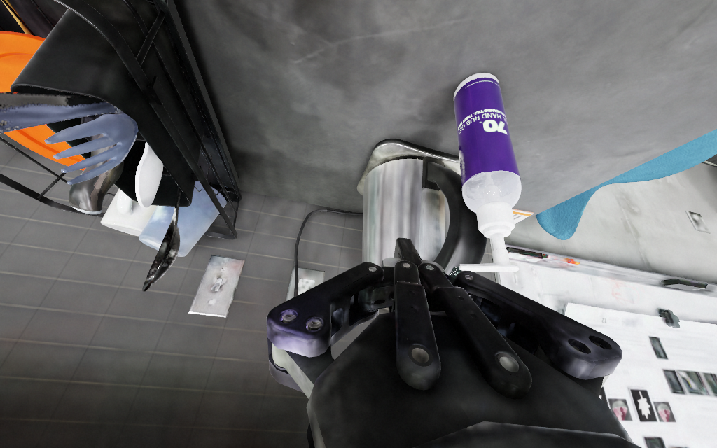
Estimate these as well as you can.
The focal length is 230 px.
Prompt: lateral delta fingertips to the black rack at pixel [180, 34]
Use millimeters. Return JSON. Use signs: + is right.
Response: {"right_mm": -200}

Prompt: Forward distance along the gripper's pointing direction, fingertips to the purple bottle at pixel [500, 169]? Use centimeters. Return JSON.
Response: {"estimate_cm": 5.1}

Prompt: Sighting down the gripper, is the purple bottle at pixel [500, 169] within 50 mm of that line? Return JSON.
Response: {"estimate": false}

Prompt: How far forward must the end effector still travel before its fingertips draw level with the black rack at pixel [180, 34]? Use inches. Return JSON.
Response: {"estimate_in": 4.5}

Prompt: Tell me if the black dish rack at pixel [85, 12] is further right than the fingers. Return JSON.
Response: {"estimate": false}

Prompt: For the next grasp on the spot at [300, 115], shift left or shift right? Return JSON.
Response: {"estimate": "left"}

